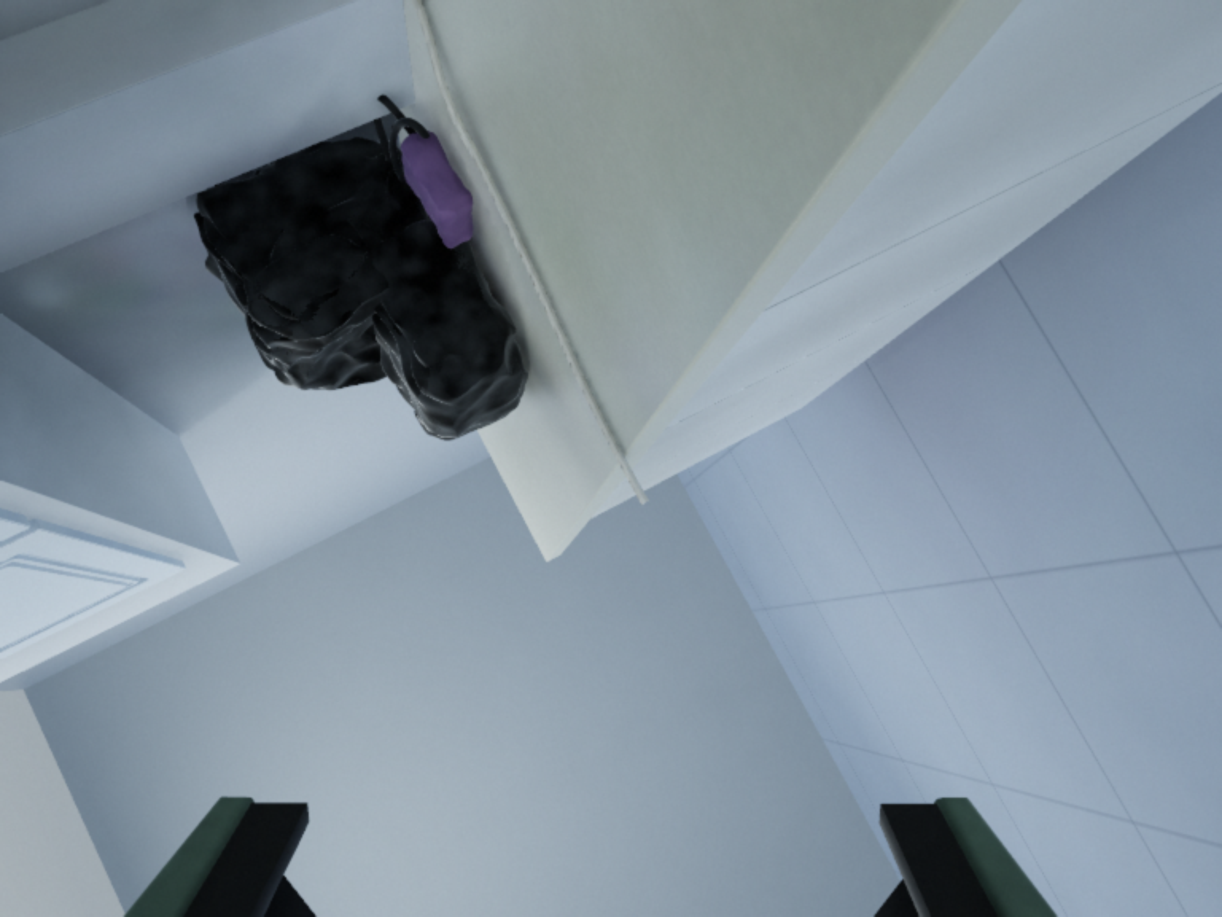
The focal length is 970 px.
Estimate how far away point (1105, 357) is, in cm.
156.7
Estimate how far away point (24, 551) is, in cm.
122.5
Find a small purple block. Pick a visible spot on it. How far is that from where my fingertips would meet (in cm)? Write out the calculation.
Where the fingertips would meet: at (596, 808), depth ≈ 14.6 cm
Small purple block: at (422, 175), depth ≈ 112.2 cm
Forward = object depth - fingertip depth = 112.2 - 14.6 = 97.6 cm
Right of the fingertips ≈ -21.5 cm
Down from the fingertips ≈ -37.9 cm
Distance = sqrt(forward^2 + right^2 + down^2) = sqrt(97.6^2 + (-21.5)^2 + (-37.9)^2) = 106.9 cm
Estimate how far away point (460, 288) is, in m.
1.210
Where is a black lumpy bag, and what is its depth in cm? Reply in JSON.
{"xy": [304, 312], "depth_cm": 117.8}
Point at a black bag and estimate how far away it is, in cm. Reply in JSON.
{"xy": [451, 378], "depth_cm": 120.4}
